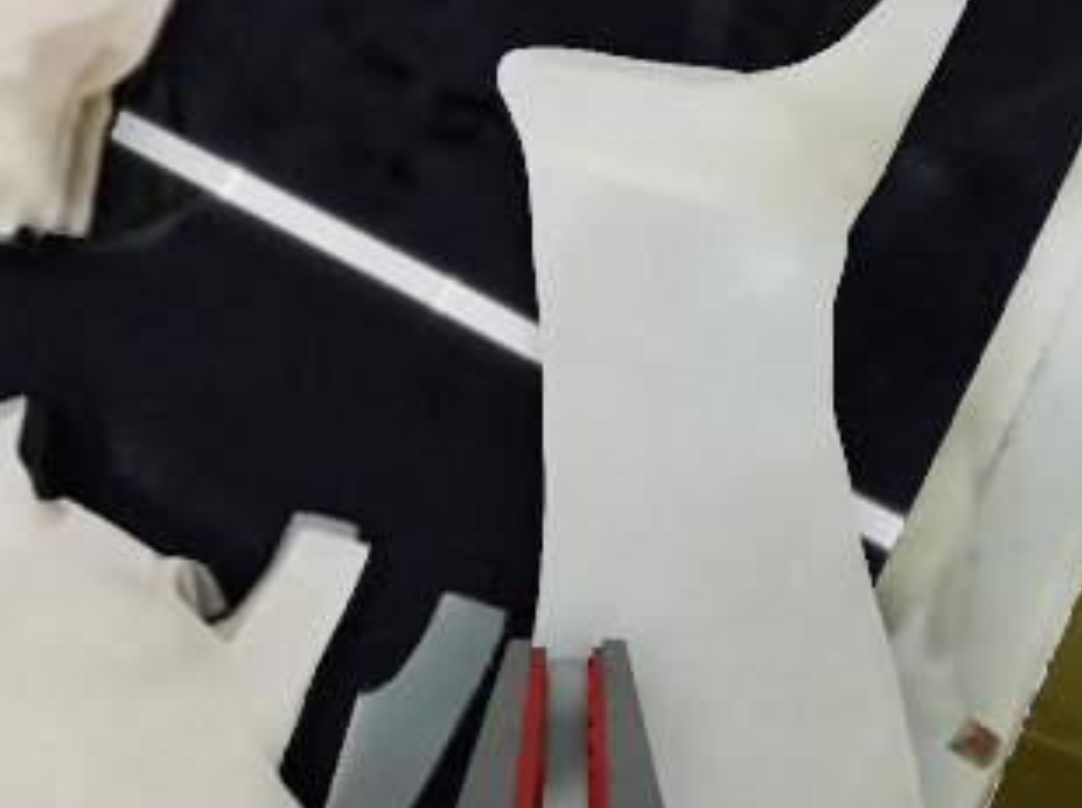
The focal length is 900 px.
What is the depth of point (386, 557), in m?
0.228
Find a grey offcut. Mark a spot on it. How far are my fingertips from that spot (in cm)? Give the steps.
Where the fingertips would meet: at (567, 699), depth ~ 18.3 cm
Grey offcut: at (369, 788), depth ~ 21.8 cm
Ahead = object depth - fingertip depth = 21.8 - 18.3 = 3.5 cm
Right of the fingertips ~ -4.9 cm
Down from the fingertips ~ 3.3 cm
Total distance = sqrt(ahead**2 + right**2 + down**2) = sqrt(3.5**2 + (-4.9)**2 + 3.3**2) = 6.9 cm
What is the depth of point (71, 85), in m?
0.225
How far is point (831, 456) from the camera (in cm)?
22.5
